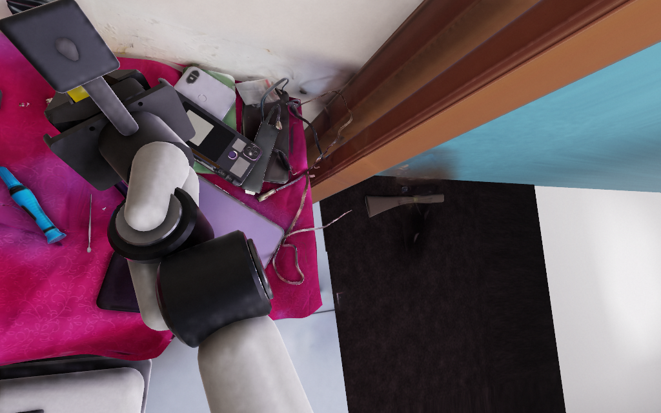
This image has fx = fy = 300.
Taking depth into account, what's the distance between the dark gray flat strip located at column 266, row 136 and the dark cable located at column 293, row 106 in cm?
8.1 cm
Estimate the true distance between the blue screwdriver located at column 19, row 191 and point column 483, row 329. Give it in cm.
About 157.6 cm.
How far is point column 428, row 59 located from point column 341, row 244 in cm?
Roughly 77.1 cm.
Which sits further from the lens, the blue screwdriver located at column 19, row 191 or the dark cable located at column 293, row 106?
That's the dark cable.
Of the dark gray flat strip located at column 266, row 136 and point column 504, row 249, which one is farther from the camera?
Point column 504, row 249 is deeper.
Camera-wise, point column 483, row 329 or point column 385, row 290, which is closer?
Going with point column 385, row 290.
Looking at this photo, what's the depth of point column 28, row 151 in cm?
35.0 cm from the camera.
